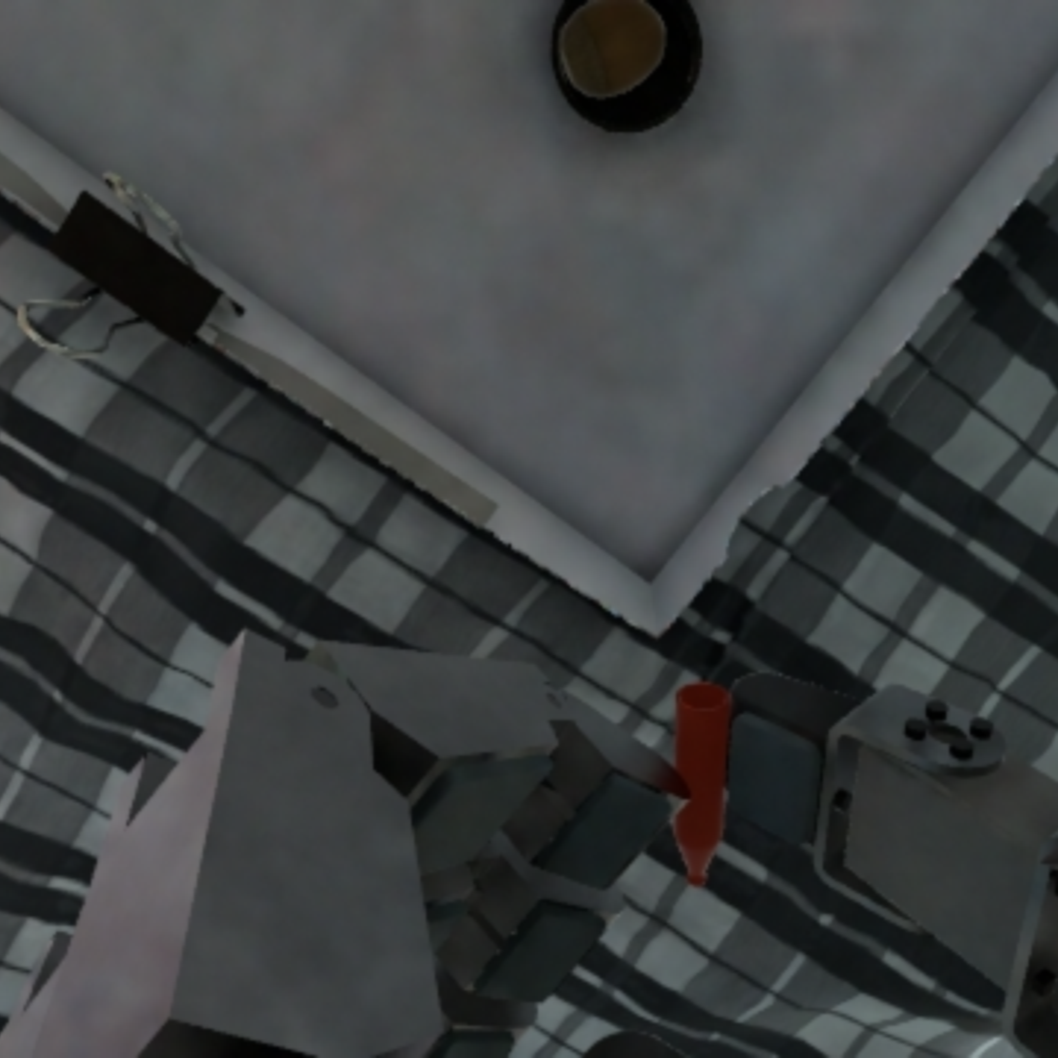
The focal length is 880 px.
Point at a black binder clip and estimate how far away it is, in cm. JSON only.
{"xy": [168, 289], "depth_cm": 18.2}
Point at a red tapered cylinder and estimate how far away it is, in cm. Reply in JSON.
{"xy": [700, 771], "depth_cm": 17.6}
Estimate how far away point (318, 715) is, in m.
0.103
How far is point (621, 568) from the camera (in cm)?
23.3
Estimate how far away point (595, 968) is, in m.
0.277
